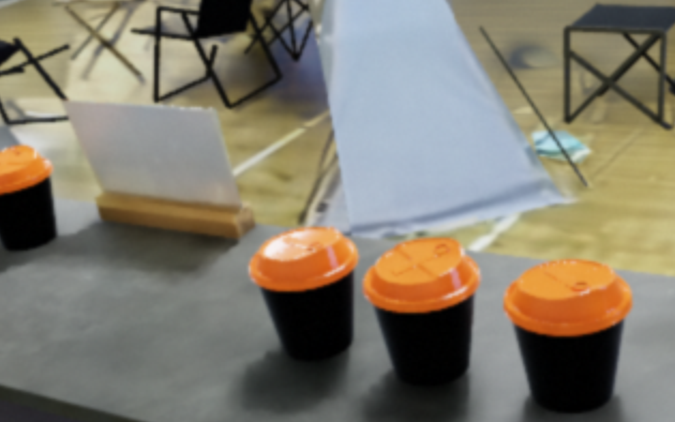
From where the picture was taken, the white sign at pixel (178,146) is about 115 centimetres away.
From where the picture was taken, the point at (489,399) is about 81 centimetres away.
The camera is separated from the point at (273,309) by 88 centimetres.
